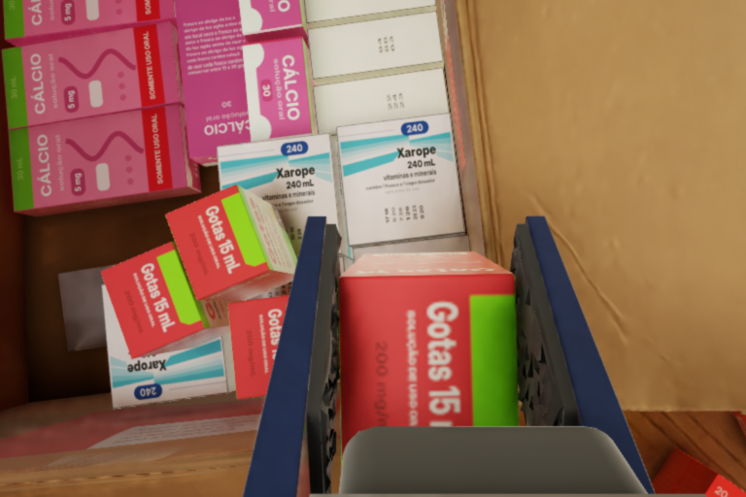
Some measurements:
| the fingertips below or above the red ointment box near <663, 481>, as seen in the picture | above |
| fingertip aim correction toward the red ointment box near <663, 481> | right: 172 millimeters, then down: 336 millimeters |
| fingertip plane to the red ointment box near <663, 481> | 230 millimeters |
